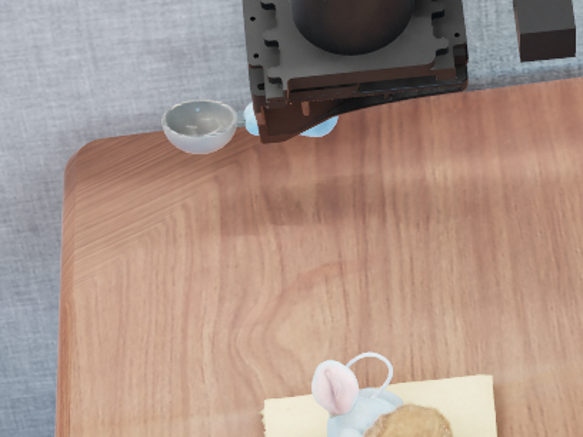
Input: distance from camera to the surface at column 367, row 400?
(a) 0.35 meters (b) 1.53 meters (c) 0.57 meters (d) 0.94 meters
Output: b
Input: distance from camera to the scoop at pixel column 212, row 116?
(a) 2.65 meters (b) 1.69 meters (c) 4.15 meters (d) 1.08 meters
Output: b
Input: distance from camera to the surface at column 279, row 300?
(a) 0.62 meters (b) 1.01 meters (c) 1.64 meters
Output: c
Input: distance from camera to the surface at column 77, row 246?
(a) 0.91 meters (b) 1.69 meters
Output: b
Input: distance from camera to the surface at column 437, row 84?
(a) 0.73 meters (b) 3.51 meters (c) 1.60 meters
Output: c
Input: distance from camera to the surface at column 576, row 222?
(a) 2.35 meters (b) 3.33 meters (c) 1.65 meters (d) 4.72 meters
Output: c
Input: need distance the scoop at pixel column 212, row 116 to the surface at column 437, row 84
(a) 0.23 meters (b) 0.05 meters (c) 0.14 meters (d) 0.09 meters
Output: c
Input: What's the range from the camera to the surface at column 383, row 14?
(a) 1.56 meters (b) 0.45 meters (c) 0.84 meters
Output: a
